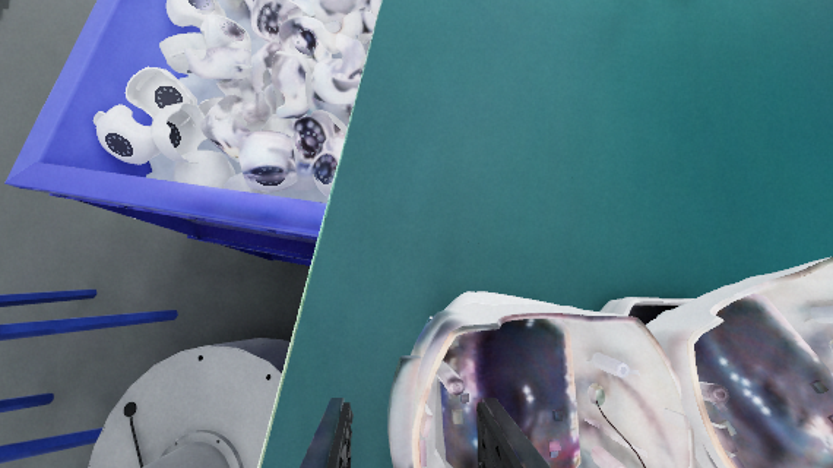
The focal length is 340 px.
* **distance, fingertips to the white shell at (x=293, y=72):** 423 mm
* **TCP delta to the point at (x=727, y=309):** right by 120 mm; up by 33 mm; forward by 24 mm
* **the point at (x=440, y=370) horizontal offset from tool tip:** right by 9 mm
